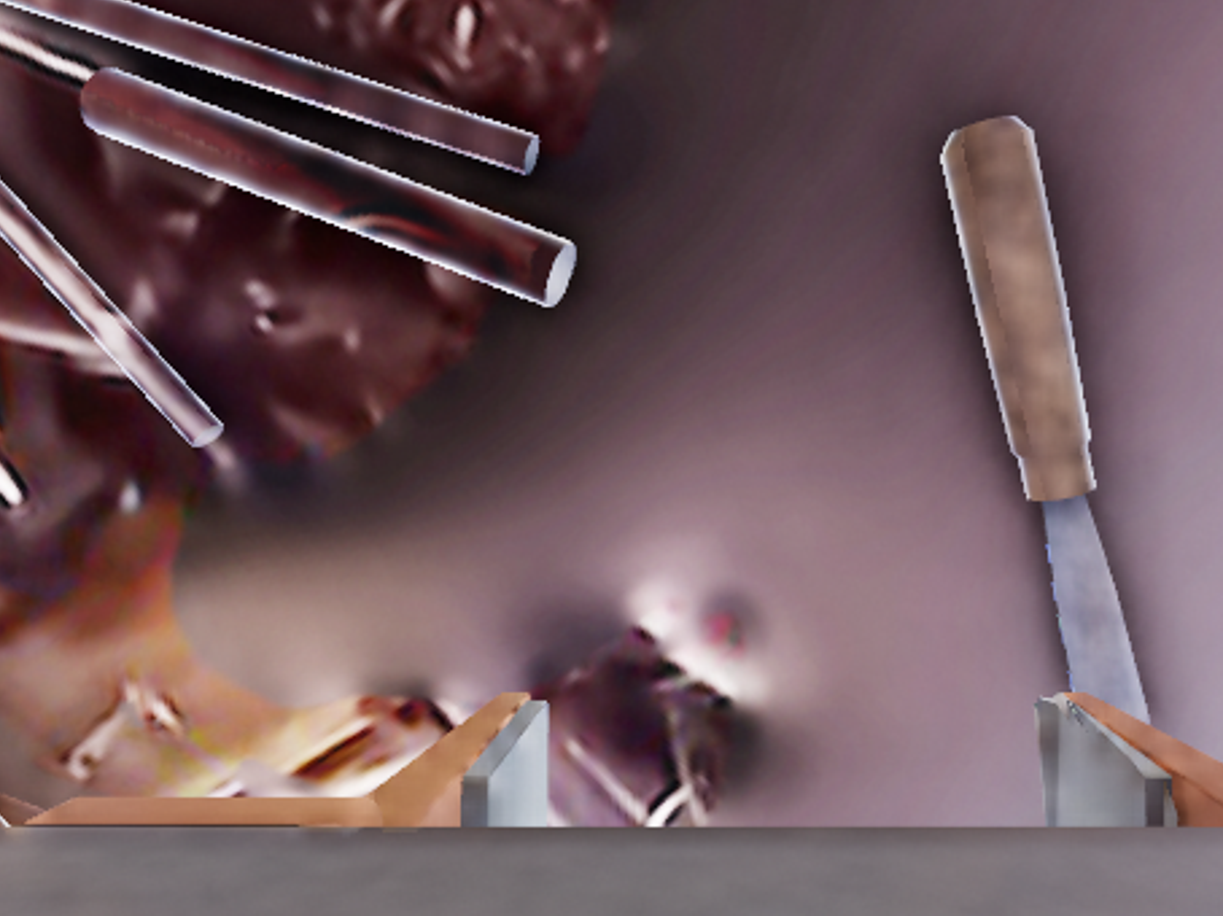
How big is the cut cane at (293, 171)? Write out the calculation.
Real size ≈ 18.6 cm
Edge pixels: (81, 90), (567, 277)
Size in the image = √((567 − 81)² + (277 − 90)²) = 521 px
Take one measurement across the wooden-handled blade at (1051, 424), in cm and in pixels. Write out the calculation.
Real size ≈ 2.5 cm
Edge pixels: (1007, 433), (1087, 417)
Size in the image = √((1087 − 1007)² + (433 − 417)²) = 82 px
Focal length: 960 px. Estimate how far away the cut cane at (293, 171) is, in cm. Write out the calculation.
Distance from the camera = focal length × real size ÷ size in the image = 960 × 18.6 ÷ 521 = 34.3 cm
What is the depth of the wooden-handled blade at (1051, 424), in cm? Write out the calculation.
Distance from the camera = focal length × real size ÷ size in the image = 960 × 2.5 ÷ 82 = 29.3 cm
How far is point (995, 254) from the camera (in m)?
0.294
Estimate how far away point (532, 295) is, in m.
0.325
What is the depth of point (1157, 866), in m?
0.060
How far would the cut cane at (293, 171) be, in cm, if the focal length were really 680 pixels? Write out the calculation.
Distance from the camera = focal length × real size ÷ size in the image = 680 × 18.6 ÷ 521 = 24.3 cm
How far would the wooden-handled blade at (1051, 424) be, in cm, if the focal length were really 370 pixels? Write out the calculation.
Distance from the camera = focal length × real size ÷ size in the image = 370 × 2.5 ÷ 82 = 11.3 cm
